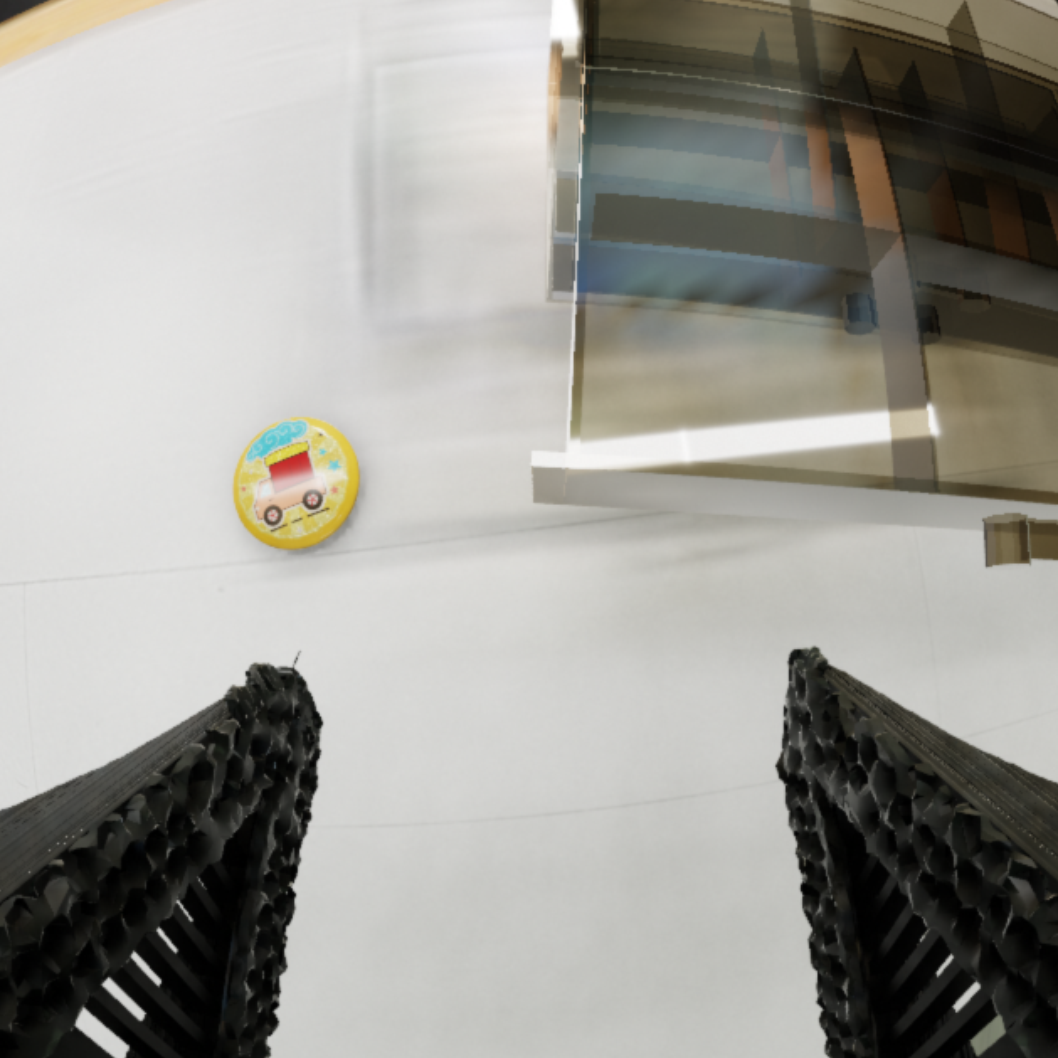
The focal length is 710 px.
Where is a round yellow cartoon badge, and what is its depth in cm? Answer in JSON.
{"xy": [278, 486], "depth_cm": 20.8}
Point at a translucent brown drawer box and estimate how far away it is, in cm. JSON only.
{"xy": [835, 145], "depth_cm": 16.1}
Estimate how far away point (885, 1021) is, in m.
0.060
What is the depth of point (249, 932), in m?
0.070
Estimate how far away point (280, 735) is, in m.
0.085
